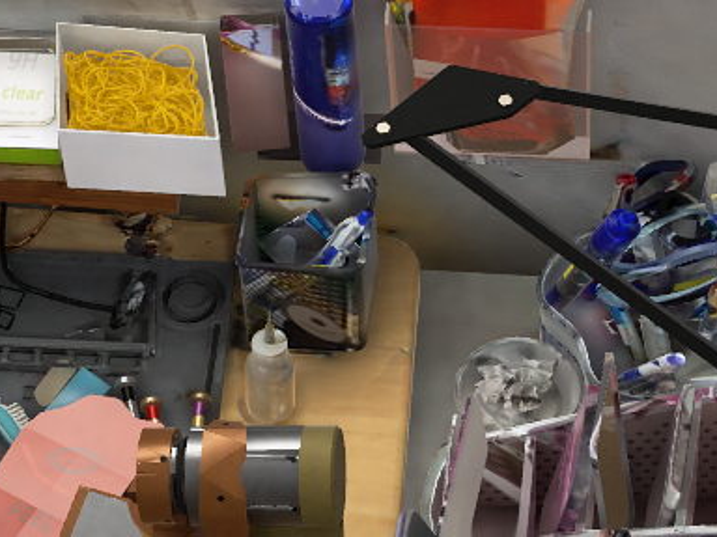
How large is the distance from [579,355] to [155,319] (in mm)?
259

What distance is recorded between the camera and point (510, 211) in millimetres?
2021

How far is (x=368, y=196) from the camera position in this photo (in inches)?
90.75

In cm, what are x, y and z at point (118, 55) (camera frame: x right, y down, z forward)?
(-14.0, -12.5, 224.3)

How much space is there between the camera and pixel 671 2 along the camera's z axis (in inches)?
86.78

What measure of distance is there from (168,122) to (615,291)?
0.339m

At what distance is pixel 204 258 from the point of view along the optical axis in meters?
2.373

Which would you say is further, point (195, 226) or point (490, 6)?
point (195, 226)

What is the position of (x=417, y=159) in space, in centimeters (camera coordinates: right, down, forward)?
(3.7, -6.8, 238.4)

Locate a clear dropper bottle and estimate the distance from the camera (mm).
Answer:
[275,407], 2285 mm

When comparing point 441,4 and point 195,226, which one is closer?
point 441,4

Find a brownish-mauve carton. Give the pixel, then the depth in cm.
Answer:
(264, 103), 228.8 cm

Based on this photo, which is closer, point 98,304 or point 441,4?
point 441,4

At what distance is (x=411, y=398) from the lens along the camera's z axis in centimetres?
239.1

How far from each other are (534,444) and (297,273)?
0.174m

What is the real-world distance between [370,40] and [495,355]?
0.223 meters

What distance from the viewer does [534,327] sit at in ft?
7.931

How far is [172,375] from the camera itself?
2.316m

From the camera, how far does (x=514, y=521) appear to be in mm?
2333
